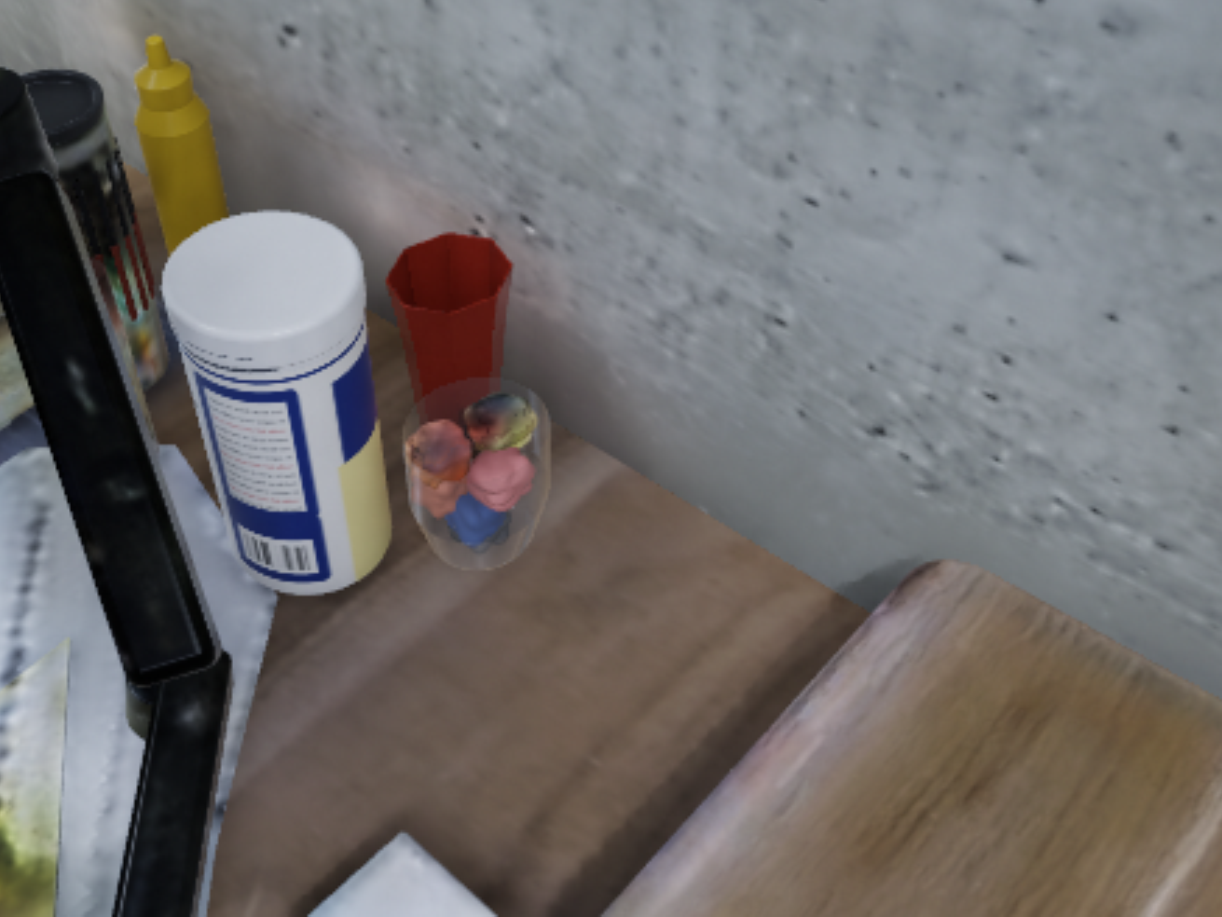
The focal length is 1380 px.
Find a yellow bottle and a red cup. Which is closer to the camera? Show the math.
Yellow bottle: pixel (177, 135), depth ≈ 99.1 cm
Red cup: pixel (451, 342), depth ≈ 85.2 cm
Compare the depths: 85.2 < 99.1
Closer to the camera: red cup
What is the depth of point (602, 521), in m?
0.897
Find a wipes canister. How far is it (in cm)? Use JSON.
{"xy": [239, 303], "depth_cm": 72.8}
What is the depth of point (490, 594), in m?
0.862
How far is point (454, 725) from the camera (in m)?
0.797
